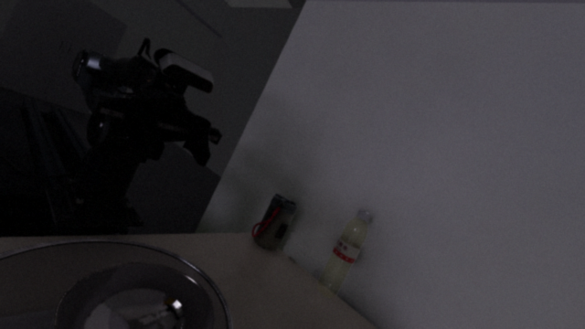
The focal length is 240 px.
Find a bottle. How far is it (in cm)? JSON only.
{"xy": [349, 246], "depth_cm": 55.6}
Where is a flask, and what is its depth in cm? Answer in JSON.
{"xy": [276, 232], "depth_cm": 65.6}
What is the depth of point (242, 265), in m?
0.53
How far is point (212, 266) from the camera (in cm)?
47.1
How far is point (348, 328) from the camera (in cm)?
48.7
